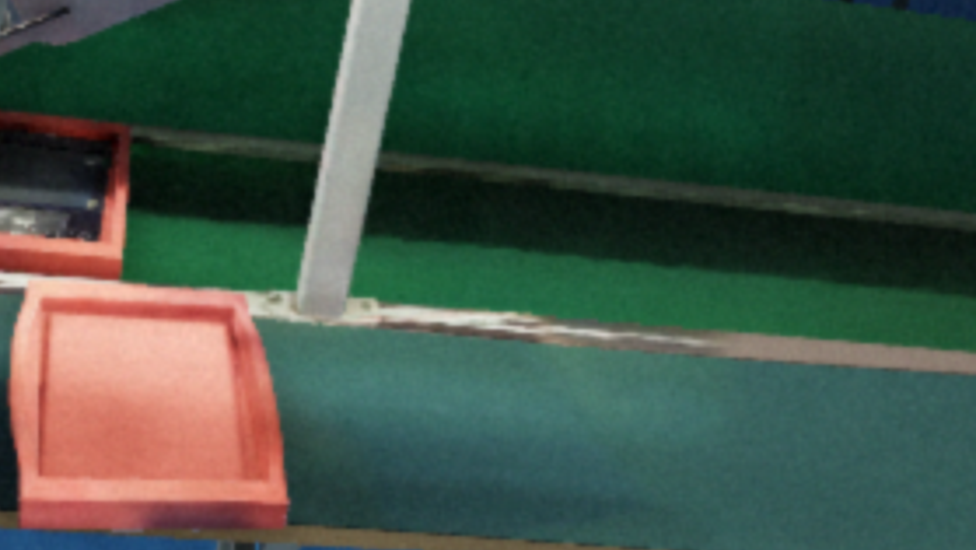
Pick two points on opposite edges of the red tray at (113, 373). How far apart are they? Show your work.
Actual size ≈ 22.7 cm
Edges: (10, 404), (275, 404)
Size in pixels = 275 - 10 = 265 px
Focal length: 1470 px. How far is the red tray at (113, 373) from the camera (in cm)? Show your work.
Distance from the camera = focal length · actual size / size in pixels = 1470 · 22.7 / 265 = 125.9 cm
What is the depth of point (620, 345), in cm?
157.6
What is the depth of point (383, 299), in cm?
158.1
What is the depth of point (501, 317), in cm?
158.1
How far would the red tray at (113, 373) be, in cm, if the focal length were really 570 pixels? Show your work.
Distance from the camera = focal length · actual size / size in pixels = 570 · 22.7 / 265 = 48.8 cm
